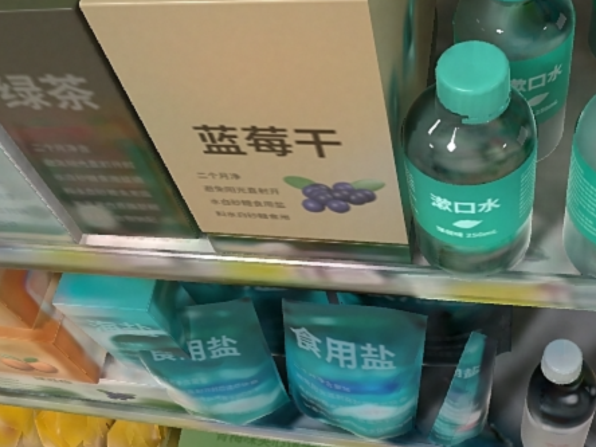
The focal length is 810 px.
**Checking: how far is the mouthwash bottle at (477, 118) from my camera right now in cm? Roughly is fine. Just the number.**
37

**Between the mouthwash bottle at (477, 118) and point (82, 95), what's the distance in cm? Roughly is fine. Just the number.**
19

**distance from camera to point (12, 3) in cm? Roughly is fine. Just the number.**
36

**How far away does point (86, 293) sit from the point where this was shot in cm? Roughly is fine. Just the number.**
66

